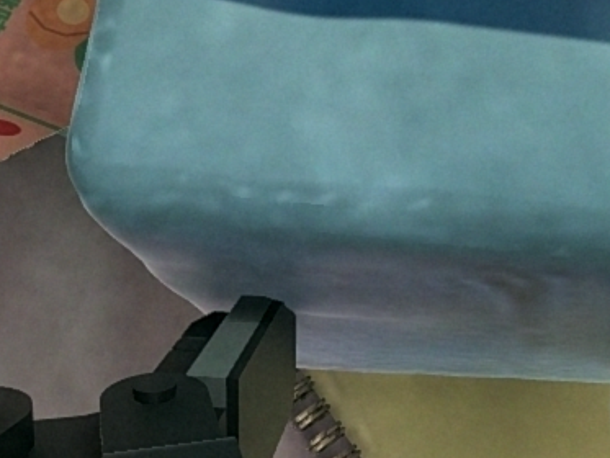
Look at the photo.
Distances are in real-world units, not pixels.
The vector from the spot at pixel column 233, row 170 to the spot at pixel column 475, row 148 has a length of 2.9 centimeters.
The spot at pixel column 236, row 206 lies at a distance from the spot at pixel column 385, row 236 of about 1.8 centimeters.
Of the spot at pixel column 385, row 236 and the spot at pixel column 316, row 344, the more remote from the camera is the spot at pixel column 316, row 344.
